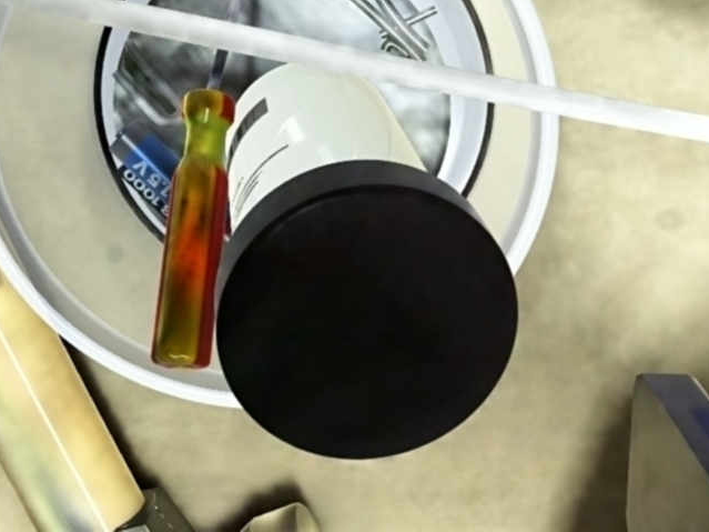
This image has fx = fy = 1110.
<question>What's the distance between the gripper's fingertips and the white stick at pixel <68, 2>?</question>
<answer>around 0.110 m</answer>
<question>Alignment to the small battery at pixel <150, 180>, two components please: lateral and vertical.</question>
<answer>0.045 m left, then 0.000 m up</answer>
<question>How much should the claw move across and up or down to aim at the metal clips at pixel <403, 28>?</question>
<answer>0.016 m right, then 0.036 m up</answer>
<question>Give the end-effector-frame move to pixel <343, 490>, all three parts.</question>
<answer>0.001 m right, then 0.089 m down, then 0.149 m forward</answer>
